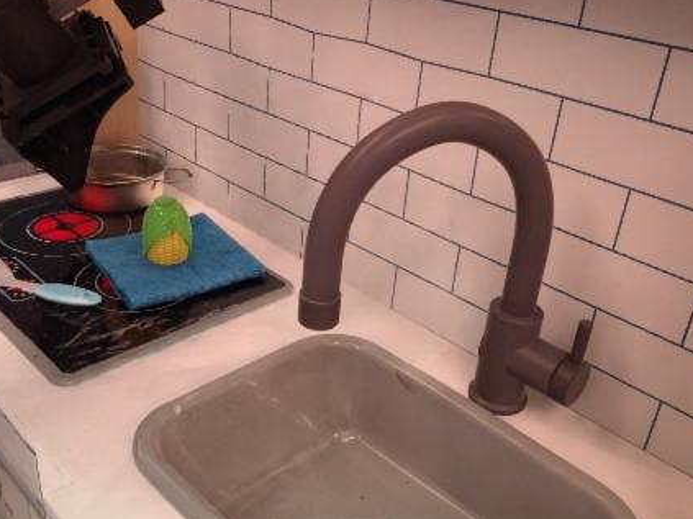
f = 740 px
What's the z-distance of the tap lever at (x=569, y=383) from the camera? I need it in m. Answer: Close to 0.416 m.
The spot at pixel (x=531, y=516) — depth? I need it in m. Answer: Looks like 0.432 m.
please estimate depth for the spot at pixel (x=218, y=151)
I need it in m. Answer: I'd say 0.655 m.
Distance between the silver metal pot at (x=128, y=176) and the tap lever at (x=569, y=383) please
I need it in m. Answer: Around 0.481 m, point to point.
